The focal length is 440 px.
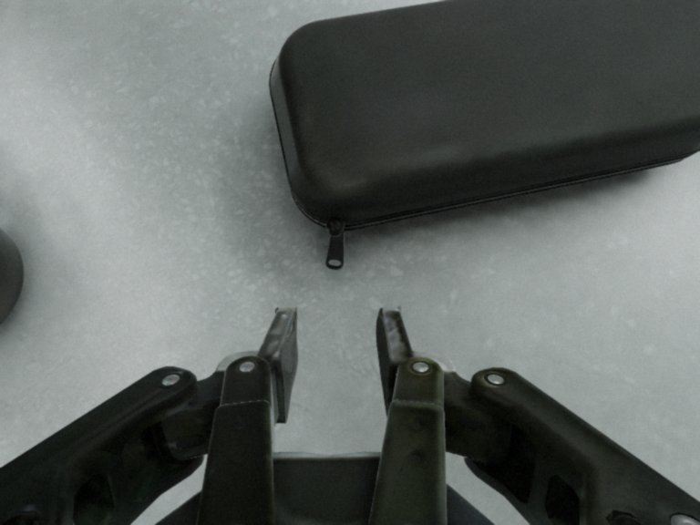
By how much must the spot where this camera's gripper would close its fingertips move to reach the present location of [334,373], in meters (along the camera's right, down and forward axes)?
(-0.004, 0.032, 0.069)

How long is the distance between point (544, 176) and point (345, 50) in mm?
114

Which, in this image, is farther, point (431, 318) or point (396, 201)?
point (431, 318)

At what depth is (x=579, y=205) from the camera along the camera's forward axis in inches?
10.21

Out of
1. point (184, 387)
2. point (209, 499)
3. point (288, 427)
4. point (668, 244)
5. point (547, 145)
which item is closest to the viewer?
point (209, 499)

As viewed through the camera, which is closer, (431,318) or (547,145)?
(547,145)

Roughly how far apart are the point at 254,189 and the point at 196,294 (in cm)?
6.7

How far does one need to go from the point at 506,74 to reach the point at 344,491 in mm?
197

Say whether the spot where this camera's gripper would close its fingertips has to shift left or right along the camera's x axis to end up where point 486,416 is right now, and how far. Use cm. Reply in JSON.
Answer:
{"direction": "right", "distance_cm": 3.9}

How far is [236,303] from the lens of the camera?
24.0 cm

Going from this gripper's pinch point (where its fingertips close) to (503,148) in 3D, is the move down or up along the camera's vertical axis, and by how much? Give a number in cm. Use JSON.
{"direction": "up", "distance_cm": 7.9}

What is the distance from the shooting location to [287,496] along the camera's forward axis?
3.17 inches

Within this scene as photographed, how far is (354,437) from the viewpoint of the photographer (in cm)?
22.9

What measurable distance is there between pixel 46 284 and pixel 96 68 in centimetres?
13.0

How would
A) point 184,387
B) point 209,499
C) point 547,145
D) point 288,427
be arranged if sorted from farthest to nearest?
point 288,427 > point 547,145 > point 184,387 > point 209,499

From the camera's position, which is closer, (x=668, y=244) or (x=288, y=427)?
(x=288, y=427)

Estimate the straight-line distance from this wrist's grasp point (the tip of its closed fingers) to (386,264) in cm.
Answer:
8.9

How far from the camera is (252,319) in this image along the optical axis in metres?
0.24

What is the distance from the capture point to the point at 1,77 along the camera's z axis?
10.21 inches

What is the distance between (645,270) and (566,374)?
0.255ft

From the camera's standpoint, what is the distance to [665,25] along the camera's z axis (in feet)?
0.72

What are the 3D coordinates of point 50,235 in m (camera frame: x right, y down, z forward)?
(-0.164, -0.015, 0.242)

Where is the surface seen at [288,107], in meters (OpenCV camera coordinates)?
(-0.029, -0.072, 0.205)

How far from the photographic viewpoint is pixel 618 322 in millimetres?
247

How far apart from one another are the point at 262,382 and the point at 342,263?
0.12 m

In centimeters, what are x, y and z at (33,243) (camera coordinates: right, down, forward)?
(-17.3, -1.0, 24.1)

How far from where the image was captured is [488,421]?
0.11 meters
